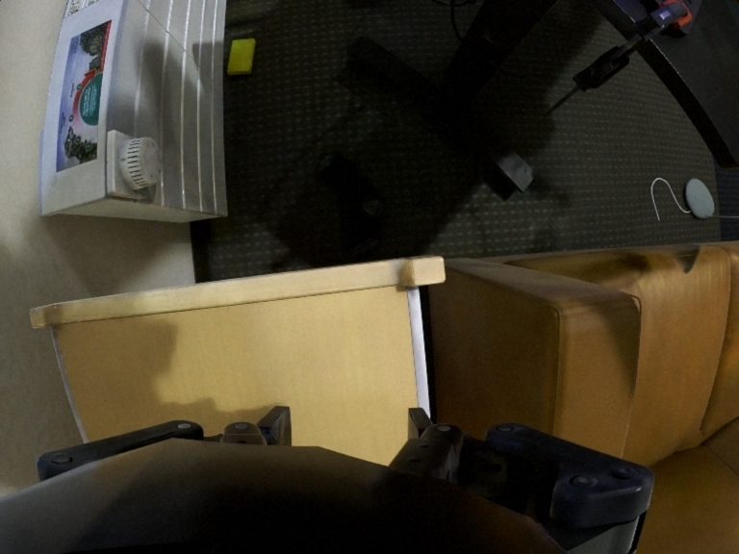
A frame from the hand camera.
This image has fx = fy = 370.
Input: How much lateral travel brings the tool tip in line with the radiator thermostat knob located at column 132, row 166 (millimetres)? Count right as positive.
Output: -265
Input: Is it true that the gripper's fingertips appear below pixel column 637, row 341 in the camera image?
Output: yes
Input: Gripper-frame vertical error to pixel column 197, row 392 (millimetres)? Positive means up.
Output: -16
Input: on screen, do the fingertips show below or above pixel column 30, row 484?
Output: above
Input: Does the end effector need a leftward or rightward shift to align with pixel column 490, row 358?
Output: right
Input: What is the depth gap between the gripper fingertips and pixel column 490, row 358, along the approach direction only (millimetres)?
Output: 311
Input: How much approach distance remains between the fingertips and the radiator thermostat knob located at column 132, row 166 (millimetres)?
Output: 172
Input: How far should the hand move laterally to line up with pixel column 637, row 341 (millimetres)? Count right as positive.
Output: +269
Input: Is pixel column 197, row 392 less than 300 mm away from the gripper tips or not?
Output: yes
